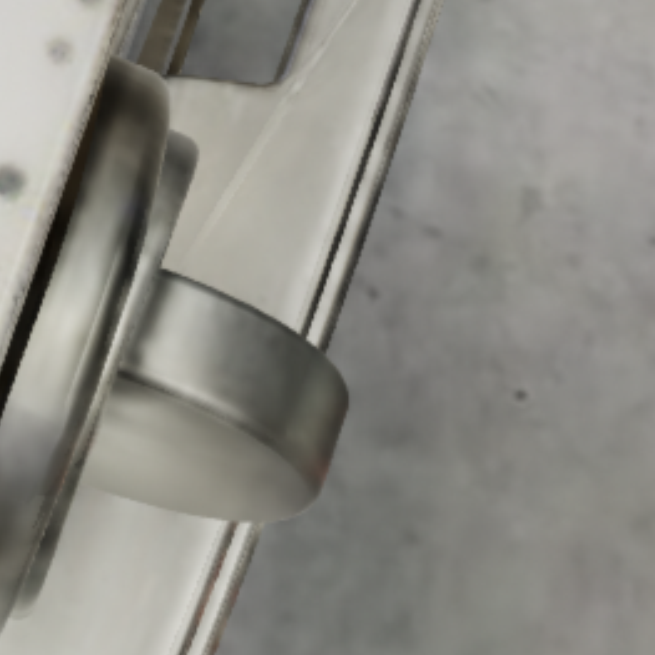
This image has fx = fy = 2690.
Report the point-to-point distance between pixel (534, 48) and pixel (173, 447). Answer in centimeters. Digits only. 63.1
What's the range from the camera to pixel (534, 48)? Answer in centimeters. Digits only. 86.3
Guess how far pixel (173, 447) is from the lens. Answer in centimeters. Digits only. 24.5
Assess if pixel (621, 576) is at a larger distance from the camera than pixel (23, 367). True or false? True
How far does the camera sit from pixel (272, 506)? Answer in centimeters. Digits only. 25.4
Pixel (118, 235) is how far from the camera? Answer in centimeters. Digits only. 22.6
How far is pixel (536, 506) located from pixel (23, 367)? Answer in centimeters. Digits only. 59.6
